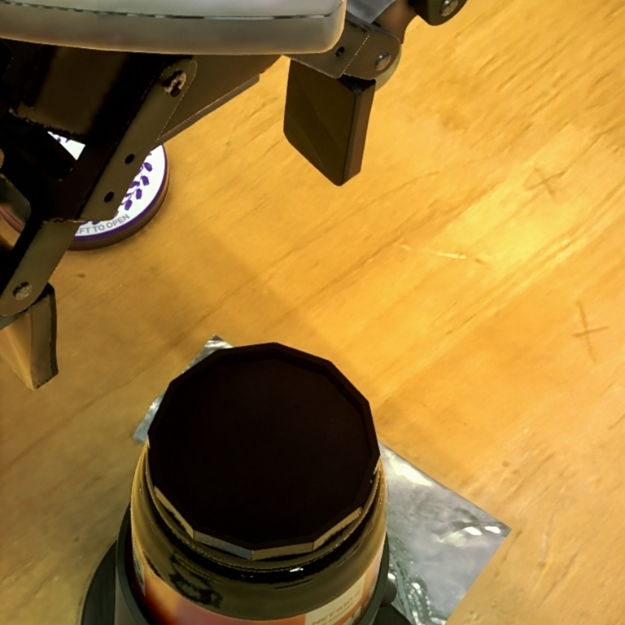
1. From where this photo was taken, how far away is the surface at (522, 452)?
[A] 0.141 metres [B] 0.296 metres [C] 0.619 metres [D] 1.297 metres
[C] 0.619 metres
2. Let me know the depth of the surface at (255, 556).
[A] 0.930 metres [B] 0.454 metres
[B] 0.454 metres
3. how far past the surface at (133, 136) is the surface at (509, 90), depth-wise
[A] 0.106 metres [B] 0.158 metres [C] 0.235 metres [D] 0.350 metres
[D] 0.350 metres
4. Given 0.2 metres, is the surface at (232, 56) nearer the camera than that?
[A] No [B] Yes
[A] No
